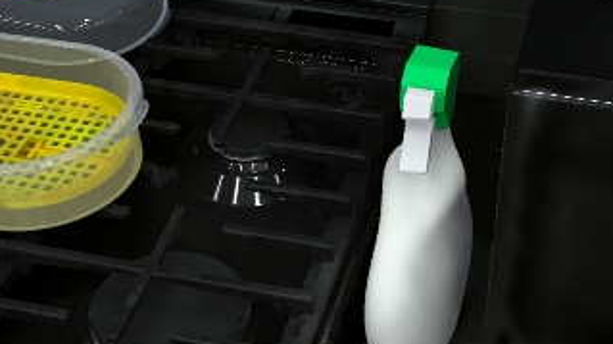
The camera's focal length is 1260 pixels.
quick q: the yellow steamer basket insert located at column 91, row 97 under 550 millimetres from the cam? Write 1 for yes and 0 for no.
0

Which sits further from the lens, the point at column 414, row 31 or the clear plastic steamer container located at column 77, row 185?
the point at column 414, row 31

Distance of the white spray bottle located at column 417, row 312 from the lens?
931 millimetres

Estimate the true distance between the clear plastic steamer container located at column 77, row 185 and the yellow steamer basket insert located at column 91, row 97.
136 millimetres

